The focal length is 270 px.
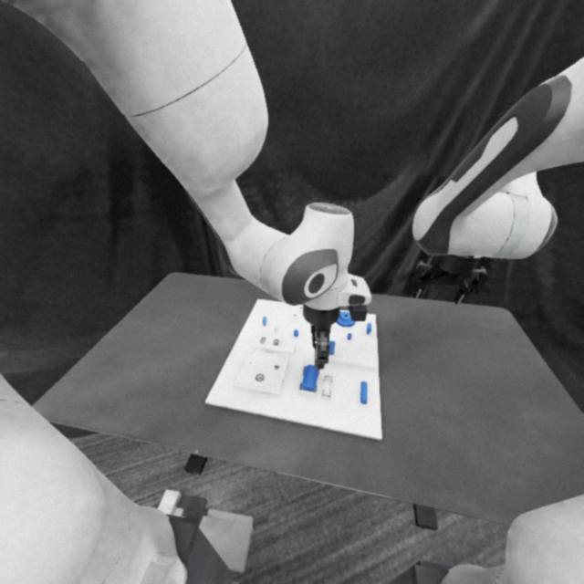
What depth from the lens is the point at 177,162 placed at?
21.9 cm

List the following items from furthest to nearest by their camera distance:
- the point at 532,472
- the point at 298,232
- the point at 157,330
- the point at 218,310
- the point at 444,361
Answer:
the point at 218,310 > the point at 157,330 > the point at 444,361 > the point at 532,472 > the point at 298,232

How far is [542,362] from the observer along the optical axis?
0.70 meters

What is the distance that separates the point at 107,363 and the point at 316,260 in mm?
651

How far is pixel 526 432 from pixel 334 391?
1.302ft

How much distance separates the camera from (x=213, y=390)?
62.9 centimetres

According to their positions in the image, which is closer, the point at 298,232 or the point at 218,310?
the point at 298,232

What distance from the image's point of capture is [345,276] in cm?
46.9

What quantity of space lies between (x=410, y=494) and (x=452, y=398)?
0.24 metres

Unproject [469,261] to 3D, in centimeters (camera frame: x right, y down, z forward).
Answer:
(34.6, -6.0, 52.5)

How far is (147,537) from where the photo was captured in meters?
0.34

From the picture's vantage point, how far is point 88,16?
0.14 metres

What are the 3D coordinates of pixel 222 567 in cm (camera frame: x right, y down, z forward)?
(-16.5, 65.0, 63.6)

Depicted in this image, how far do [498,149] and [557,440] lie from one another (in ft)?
2.00

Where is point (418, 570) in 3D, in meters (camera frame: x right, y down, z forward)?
(0.179, 0.395, 0.382)

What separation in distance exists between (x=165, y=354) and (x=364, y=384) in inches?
20.43

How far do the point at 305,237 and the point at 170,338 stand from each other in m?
0.57

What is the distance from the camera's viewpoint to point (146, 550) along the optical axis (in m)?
0.34

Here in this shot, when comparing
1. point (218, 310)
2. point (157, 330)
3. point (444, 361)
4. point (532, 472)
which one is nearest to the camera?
point (532, 472)

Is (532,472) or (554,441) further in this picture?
(554,441)

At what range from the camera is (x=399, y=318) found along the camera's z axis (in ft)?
2.74

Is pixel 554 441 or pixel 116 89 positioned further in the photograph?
pixel 554 441

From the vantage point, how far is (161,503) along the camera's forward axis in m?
1.02
